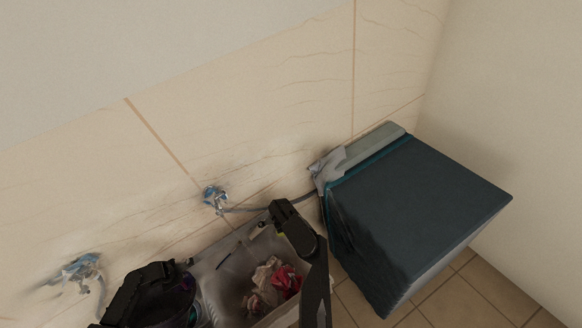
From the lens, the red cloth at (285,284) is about 117cm away.
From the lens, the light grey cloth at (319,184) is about 129cm away.
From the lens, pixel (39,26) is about 50cm away.
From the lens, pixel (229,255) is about 124cm away.
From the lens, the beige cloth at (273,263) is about 128cm away.
